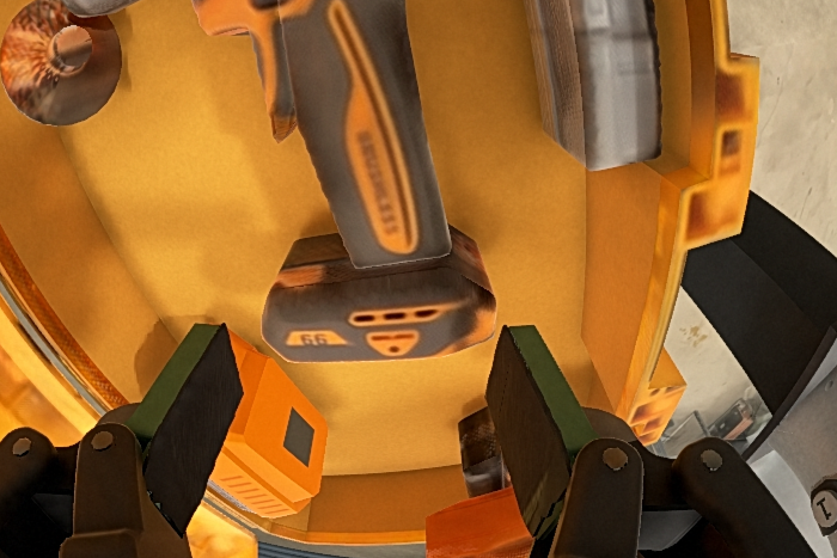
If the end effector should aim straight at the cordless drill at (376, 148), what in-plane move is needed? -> 0.1 inches right; 1.8 inches up
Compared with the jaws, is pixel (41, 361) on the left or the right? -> Left
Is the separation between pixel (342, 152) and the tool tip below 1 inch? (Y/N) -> N
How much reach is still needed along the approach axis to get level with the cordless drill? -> 1.7 inches
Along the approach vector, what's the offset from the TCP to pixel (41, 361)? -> 1.3 inches
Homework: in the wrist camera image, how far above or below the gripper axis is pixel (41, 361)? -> 2.2 inches down
